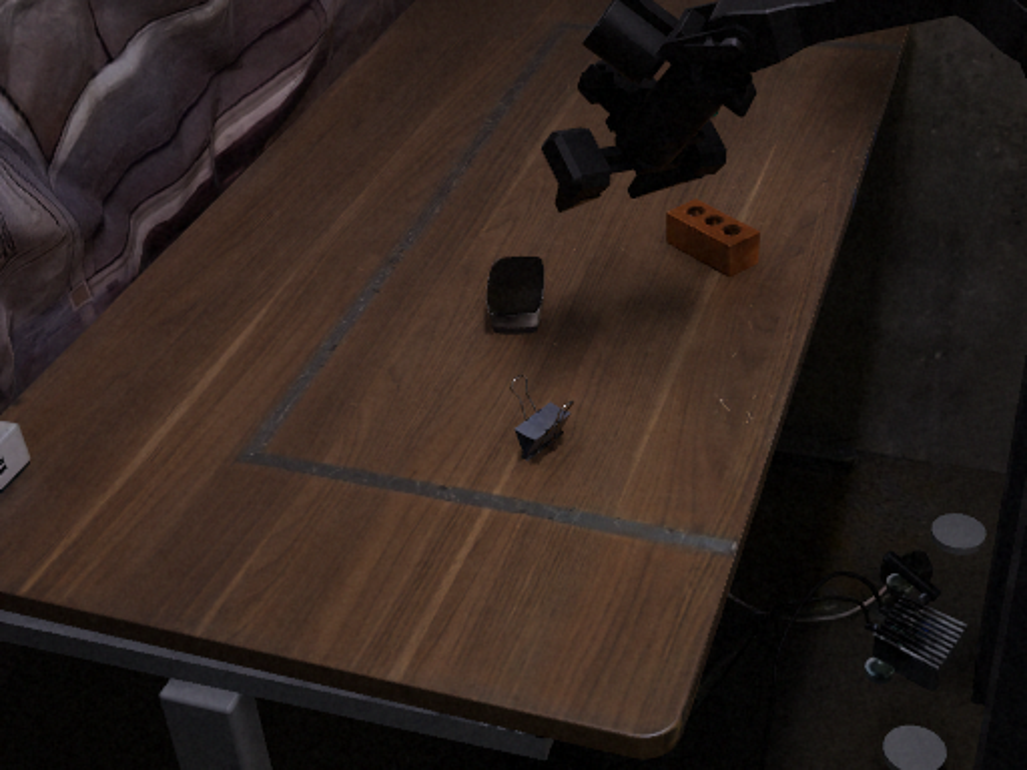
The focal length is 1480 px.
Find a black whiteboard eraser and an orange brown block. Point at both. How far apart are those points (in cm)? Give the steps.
Black whiteboard eraser: pixel (512, 287), depth ≈ 153.9 cm
Orange brown block: pixel (737, 247), depth ≈ 156.4 cm
Gap across the image ≈ 24.1 cm
Depth gap = 156.4 - 153.9 = 2.5 cm
Straight-line distance = √(gap across the image² + depth gap²) = √(24.1² + 2.5²) = 24.2 cm
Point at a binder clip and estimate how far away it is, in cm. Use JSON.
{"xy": [538, 434], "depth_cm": 133.2}
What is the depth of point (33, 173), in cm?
148.8
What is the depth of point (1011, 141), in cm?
227.8
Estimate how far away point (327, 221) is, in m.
1.74
